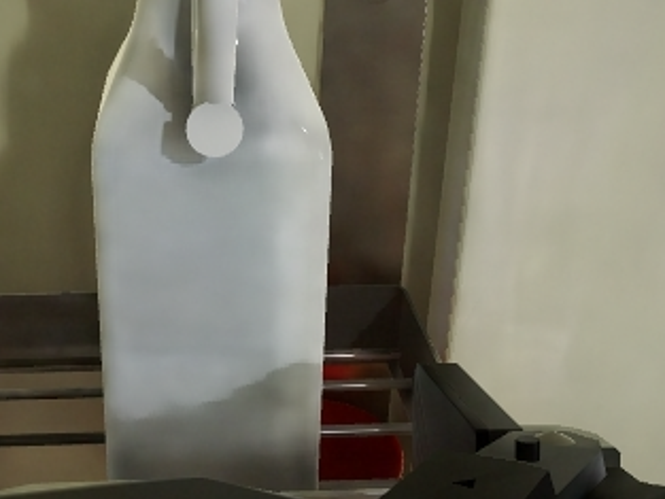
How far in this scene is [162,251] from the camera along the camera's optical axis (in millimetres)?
187

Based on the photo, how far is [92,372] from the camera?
0.279 metres

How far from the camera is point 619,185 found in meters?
0.258

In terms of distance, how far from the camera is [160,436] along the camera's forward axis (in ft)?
0.674

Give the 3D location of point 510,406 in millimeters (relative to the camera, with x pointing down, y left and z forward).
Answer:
(43, -48, 283)

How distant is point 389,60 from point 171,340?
98 millimetres

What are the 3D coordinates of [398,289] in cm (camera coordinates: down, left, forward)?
(1.1, -1.7, 27.7)

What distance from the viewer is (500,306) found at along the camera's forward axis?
0.880ft

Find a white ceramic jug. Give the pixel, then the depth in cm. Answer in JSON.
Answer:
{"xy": [194, 374], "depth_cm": 20.0}

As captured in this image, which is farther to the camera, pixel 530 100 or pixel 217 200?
pixel 530 100

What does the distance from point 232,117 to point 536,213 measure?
11.3 centimetres

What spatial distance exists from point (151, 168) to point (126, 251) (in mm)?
18

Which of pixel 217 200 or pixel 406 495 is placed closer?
pixel 406 495

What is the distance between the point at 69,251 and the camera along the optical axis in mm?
261

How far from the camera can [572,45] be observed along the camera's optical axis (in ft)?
0.785

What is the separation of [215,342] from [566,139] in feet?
0.350

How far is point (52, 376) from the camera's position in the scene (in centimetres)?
27.8

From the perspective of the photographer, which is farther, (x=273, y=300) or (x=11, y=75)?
(x=11, y=75)
